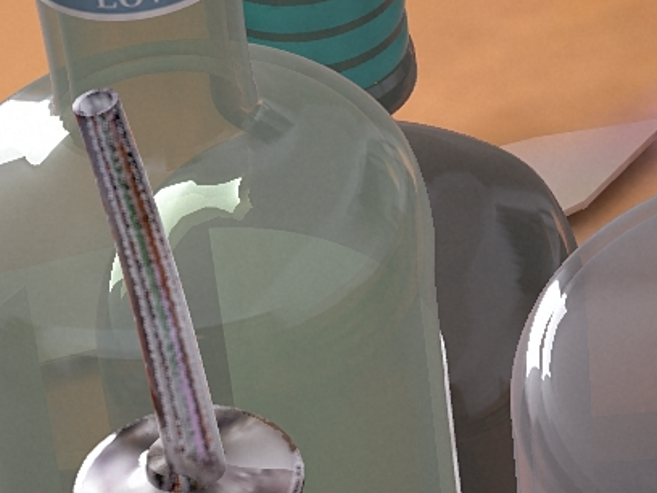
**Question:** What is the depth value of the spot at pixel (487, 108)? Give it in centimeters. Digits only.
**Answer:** 85.6

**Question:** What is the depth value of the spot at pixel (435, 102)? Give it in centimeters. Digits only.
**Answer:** 86.0

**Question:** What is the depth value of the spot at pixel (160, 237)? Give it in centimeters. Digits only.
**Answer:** 41.5

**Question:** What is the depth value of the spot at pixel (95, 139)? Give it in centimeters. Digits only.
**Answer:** 40.5

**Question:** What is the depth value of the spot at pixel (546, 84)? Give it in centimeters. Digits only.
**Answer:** 86.0

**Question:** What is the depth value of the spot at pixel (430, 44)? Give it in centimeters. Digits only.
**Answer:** 88.0

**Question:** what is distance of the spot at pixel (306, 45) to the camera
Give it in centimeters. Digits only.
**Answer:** 59.2

